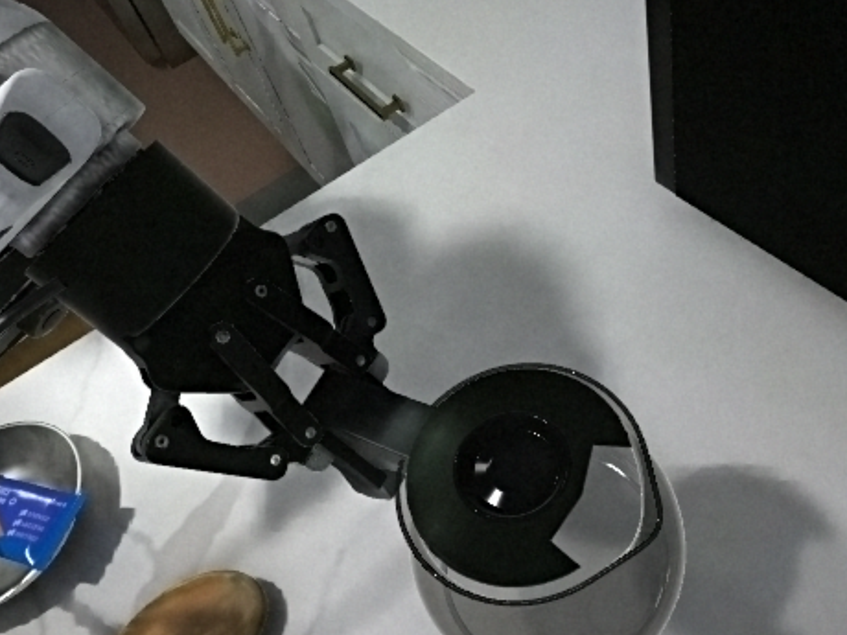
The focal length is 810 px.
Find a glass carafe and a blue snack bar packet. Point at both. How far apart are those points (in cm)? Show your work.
Glass carafe: pixel (593, 565), depth ~ 38.0 cm
Blue snack bar packet: pixel (10, 512), depth ~ 50.0 cm
Offset in the image plane ~ 34.0 cm
Depth offset = 50.0 - 38.0 = 12.0 cm
Straight-line distance = sqrt(offset in the image plane**2 + depth offset**2) = sqrt(34.0**2 + 12.0**2) = 36.1 cm
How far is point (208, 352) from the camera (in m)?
0.33
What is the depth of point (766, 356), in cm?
49.7
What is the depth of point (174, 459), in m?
0.32
